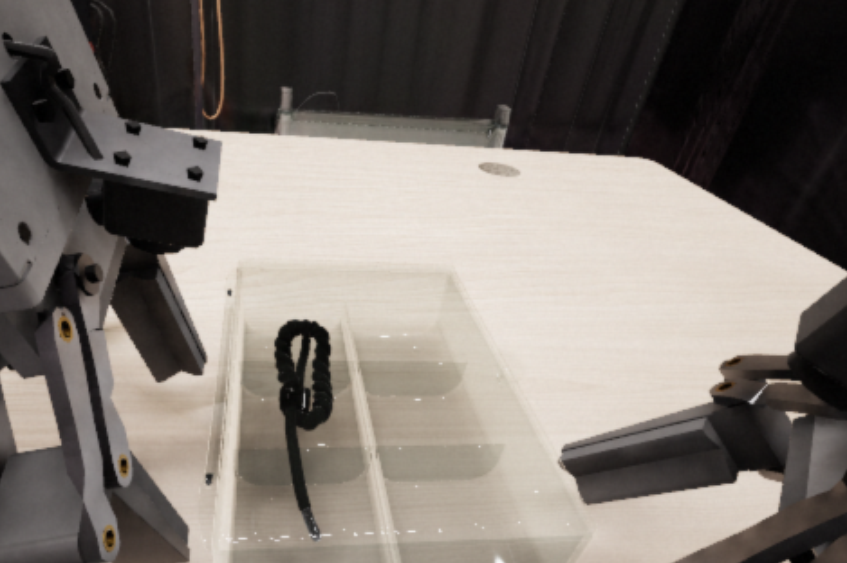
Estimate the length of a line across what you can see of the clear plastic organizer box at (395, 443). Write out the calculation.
True size ~ 12.6 cm
Opposite edges: (207, 443), (550, 443)
Size in the image = 550 - 207 = 343 px
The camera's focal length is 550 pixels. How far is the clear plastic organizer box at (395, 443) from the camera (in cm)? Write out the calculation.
Distance from the camera = focal length * true size / size in the image = 550 * 12.6 / 343 = 20.2 cm
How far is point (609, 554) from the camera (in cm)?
23.0
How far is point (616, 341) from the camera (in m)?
0.36
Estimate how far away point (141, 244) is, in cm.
14.2
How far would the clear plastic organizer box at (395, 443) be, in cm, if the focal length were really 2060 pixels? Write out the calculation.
Distance from the camera = focal length * true size / size in the image = 2060 * 12.6 / 343 = 75.7 cm
